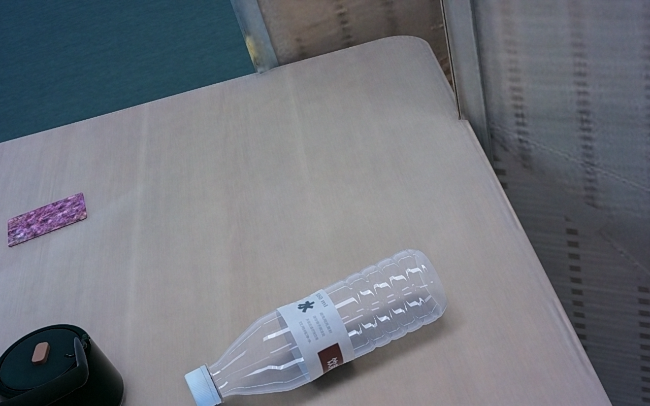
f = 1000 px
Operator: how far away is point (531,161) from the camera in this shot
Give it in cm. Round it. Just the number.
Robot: 101
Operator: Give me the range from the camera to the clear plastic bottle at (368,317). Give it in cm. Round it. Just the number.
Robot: 74
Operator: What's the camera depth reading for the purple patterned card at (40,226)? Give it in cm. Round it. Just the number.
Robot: 104
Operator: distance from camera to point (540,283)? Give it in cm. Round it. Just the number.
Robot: 79
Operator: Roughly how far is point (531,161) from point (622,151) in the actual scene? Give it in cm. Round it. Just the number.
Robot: 9
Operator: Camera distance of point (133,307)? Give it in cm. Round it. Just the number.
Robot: 89
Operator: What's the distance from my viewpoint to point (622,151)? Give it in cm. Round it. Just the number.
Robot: 96
